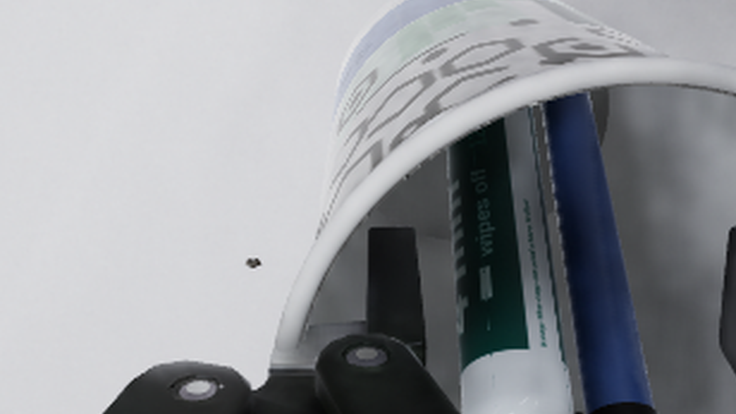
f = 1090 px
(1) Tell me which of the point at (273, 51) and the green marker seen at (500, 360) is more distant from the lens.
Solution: the point at (273, 51)
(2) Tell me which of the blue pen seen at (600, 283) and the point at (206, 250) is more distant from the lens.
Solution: the point at (206, 250)
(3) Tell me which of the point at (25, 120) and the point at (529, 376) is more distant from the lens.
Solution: the point at (25, 120)
